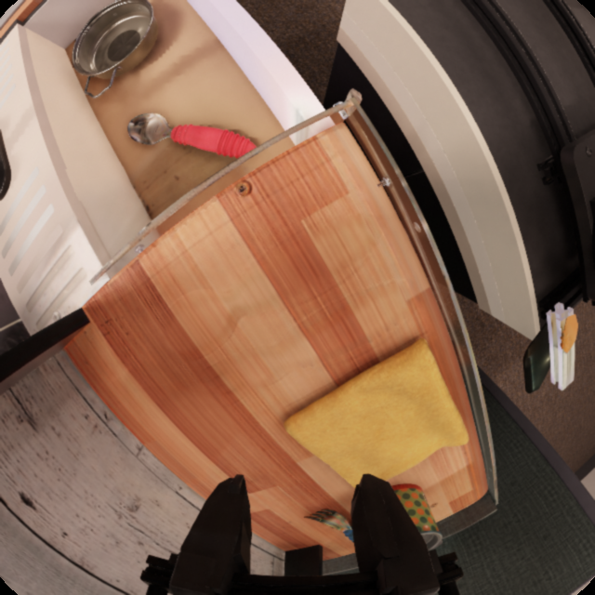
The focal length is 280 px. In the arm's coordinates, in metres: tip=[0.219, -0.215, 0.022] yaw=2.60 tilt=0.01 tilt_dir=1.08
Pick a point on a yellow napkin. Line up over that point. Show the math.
Yellow napkin: at (403, 404)
Spot straight below the gripper: (300, 385)
Offset right in the picture ≈ 0.064 m
Offset up in the picture ≈ -0.011 m
Picture right, in the arm's axes = (cos(yaw), sin(yaw)) = (cos(2.60), sin(2.60)) = (-0.857, 0.516)
Picture up, in the arm's axes = (-sin(yaw), cos(yaw)) = (-0.516, -0.857)
Move = offset right × picture right + offset up × picture up = 0.064 × (-0.857, 0.516) + (-0.011) × (-0.516, -0.857) = (-0.049, 0.042) m
New position = tip + move = (0.219, -0.215) + (-0.049, 0.042) = (0.170, -0.173) m
Distance to move = √((-0.049)² + 0.042²) = 0.065 m
Lined up to begin with (within 0.02 m)? 0.065 ≥ 0.02, so no
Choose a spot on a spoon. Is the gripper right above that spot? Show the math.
Spoon: at (149, 124)
Spot straight below the gripper: (300, 385)
Offset right in the picture ≈ -0.144 m
Offset up in the picture ≈ 0.198 m
Picture right, in the arm's axes = (cos(yaw), sin(yaw)) = (cos(2.60), sin(2.60)) = (-0.857, 0.516)
Picture up, in the arm's axes = (-sin(yaw), cos(yaw)) = (-0.516, -0.857)
Move = offset right × picture right + offset up × picture up = -0.144 × (-0.857, 0.516) + 0.198 × (-0.516, -0.857) = (0.021, -0.244) m
New position = tip + move = (0.219, -0.215) + (0.021, -0.244) = (0.240, -0.459) m
Distance to move = √(0.021² + (-0.244)²) = 0.245 m
Lined up (within 0.02 m)? 0.245 ≥ 0.02, so no
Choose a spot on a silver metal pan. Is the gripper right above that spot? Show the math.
Silver metal pan: at (118, 53)
Spot straight below the gripper: (300, 385)
Offset right in the picture ≈ -0.191 m
Offset up in the picture ≈ 0.296 m
Picture right, in the arm's axes = (cos(yaw), sin(yaw)) = (cos(2.60), sin(2.60)) = (-0.857, 0.516)
Picture up, in the arm's axes = (-sin(yaw), cos(yaw)) = (-0.516, -0.857)
Move = offset right × picture right + offset up × picture up = -0.191 × (-0.857, 0.516) + 0.296 × (-0.516, -0.857) = (0.011, -0.352) m
New position = tip + move = (0.219, -0.215) + (0.011, -0.352) = (0.230, -0.567) m
Distance to move = √(0.011² + (-0.352)²) = 0.352 m
Lined up (within 0.02 m)? 0.352 ≥ 0.02, so no
